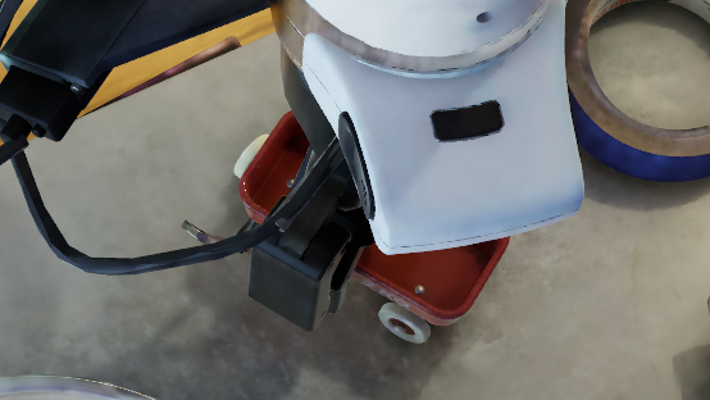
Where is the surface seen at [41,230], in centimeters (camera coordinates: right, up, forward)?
(-10.1, -1.0, 73.2)

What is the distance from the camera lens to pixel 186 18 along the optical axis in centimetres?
70.5

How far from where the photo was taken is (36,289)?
0.885 meters

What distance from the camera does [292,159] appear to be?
88.8 cm

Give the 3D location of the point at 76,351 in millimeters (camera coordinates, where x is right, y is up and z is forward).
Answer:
(-107, -59, 876)

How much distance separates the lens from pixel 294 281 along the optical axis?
76.5cm

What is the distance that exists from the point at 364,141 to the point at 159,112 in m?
0.272

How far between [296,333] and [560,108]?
0.244 meters

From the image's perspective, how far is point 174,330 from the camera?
88.3cm

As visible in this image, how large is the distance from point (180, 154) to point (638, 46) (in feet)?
0.651

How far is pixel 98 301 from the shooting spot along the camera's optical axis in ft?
2.902

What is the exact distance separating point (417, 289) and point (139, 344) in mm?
110

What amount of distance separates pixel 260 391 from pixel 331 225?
13.2 cm

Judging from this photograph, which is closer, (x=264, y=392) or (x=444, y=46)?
(x=444, y=46)

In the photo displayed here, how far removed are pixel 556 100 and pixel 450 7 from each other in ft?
0.177

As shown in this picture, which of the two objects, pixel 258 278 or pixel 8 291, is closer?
pixel 258 278

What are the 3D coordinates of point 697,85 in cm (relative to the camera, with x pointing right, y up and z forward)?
(14.3, 4.8, 94.6)

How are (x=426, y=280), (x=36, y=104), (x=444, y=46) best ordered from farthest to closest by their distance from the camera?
(x=426, y=280) > (x=36, y=104) > (x=444, y=46)

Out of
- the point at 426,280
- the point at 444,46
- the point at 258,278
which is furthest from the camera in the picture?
the point at 426,280

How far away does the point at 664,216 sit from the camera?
0.920 metres

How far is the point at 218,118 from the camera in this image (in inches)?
36.26

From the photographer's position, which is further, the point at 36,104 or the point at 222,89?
the point at 222,89

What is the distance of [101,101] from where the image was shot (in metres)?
1.757
